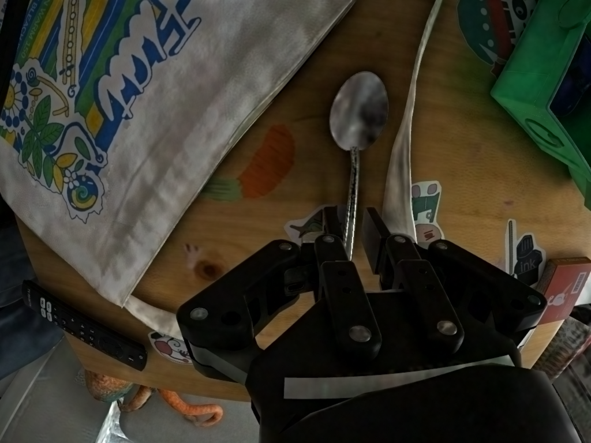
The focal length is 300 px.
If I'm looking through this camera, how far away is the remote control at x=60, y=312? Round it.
about 22 cm
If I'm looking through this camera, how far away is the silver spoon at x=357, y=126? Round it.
about 16 cm
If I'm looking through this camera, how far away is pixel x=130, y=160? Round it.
about 17 cm
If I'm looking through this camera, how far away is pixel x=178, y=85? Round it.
about 15 cm
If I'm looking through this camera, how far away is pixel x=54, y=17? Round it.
about 12 cm
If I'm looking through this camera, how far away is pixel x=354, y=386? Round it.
about 6 cm
